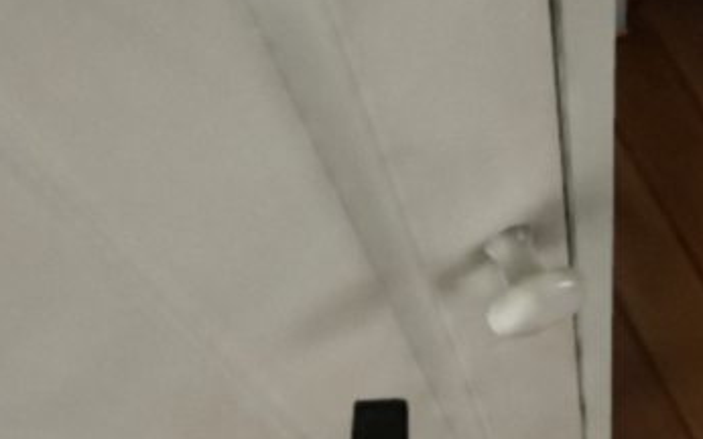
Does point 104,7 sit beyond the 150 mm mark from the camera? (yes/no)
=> Yes.
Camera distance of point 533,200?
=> 301 mm.
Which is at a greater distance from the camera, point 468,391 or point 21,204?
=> Point 468,391.
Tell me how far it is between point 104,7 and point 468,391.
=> 247 mm.
